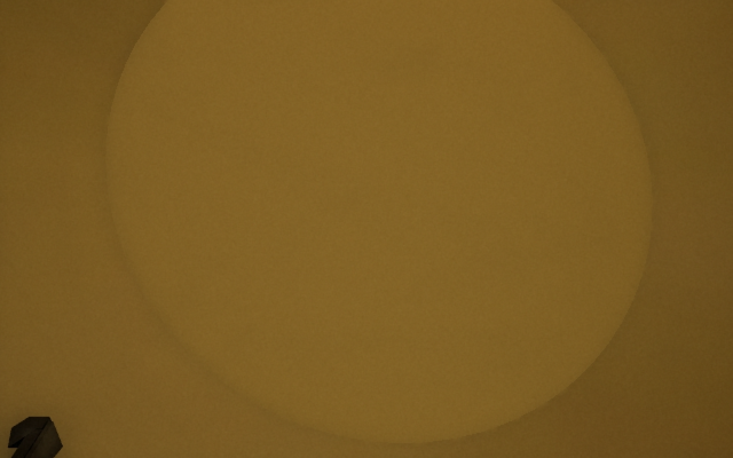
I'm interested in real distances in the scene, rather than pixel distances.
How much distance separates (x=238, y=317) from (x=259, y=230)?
1.4 cm

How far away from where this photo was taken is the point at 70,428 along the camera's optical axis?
7.2 centimetres

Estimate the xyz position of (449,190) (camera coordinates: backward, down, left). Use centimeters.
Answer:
(-8.9, -0.6, -1.4)

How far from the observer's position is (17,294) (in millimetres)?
77

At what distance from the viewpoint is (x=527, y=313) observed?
0.284 ft

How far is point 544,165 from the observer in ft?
0.294

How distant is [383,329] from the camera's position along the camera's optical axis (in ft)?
0.282

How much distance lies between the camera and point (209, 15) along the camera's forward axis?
0.305 feet

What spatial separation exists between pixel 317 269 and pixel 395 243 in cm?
1.3

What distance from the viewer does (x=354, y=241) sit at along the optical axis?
0.288 feet

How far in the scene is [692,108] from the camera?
8.7cm

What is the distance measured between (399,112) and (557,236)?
0.033m

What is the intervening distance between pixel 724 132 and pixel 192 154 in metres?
0.084

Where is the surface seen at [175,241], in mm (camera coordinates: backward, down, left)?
(-88, 2, 31)

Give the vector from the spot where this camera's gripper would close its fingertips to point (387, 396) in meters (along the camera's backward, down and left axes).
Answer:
(0.003, 0.000, 0.002)

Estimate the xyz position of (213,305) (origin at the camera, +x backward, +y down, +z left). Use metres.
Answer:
(-0.086, 0.012, 0.024)

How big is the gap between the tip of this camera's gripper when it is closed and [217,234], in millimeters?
39

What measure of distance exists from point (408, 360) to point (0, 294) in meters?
0.059

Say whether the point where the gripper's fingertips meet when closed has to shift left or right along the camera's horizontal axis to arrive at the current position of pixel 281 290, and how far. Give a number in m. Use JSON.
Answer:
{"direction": "left", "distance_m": 0.019}

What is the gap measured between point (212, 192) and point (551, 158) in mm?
56

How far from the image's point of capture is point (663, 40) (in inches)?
3.48
